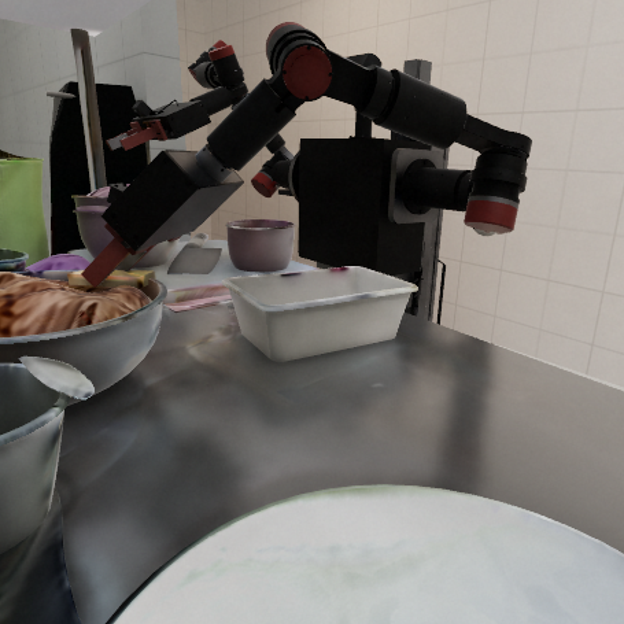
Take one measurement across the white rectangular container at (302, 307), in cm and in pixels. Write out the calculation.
Real size ≈ 21.3 cm
Edges: (238, 321), (405, 305)
Size in pixels = √((405 - 238)² + (321 - 305)²) = 168 px
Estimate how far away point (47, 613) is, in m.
0.237
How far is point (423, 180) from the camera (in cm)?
98.8
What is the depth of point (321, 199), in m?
1.173
